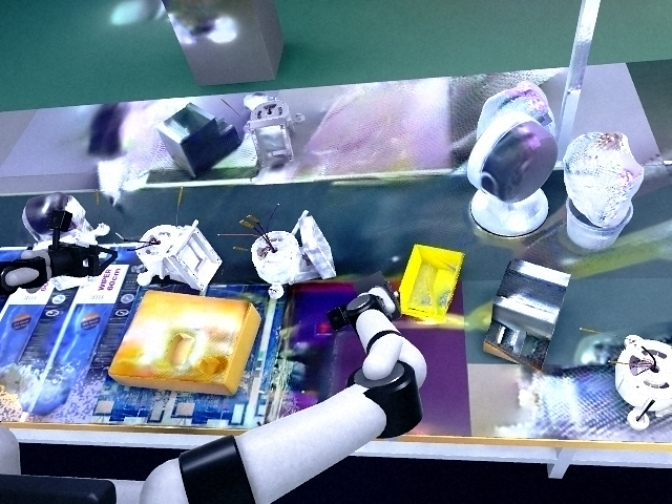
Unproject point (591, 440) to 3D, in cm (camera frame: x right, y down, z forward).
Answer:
(49.5, 36.5, 108.6)

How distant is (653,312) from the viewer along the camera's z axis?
122.9 centimetres

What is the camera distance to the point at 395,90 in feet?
6.08

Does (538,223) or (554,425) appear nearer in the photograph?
(554,425)

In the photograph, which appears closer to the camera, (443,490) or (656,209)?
(656,209)

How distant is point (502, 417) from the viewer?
1139 millimetres

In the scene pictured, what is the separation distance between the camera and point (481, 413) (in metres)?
1.15

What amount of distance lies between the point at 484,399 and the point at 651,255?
54.6cm

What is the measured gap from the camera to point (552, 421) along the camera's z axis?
3.670ft

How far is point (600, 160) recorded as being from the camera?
1189 mm

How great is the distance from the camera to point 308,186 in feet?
5.39

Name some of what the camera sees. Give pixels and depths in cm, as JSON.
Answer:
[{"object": "orange foam block", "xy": [216, 339], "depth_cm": 127.8}, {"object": "metallic block", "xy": [516, 316], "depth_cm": 116.1}, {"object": "yellow parts bin", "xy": [445, 263], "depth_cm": 135.3}, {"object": "white housing", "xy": [271, 270], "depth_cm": 134.6}, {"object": "white stand fan", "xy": [520, 204], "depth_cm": 140.1}]

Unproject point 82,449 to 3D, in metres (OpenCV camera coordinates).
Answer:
(-0.922, 0.720, 2.039)

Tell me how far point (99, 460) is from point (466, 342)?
146.7 cm

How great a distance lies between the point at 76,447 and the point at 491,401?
1603 mm

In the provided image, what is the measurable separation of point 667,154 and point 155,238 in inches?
54.06

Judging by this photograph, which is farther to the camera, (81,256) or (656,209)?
(656,209)

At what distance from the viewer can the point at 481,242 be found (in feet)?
4.66
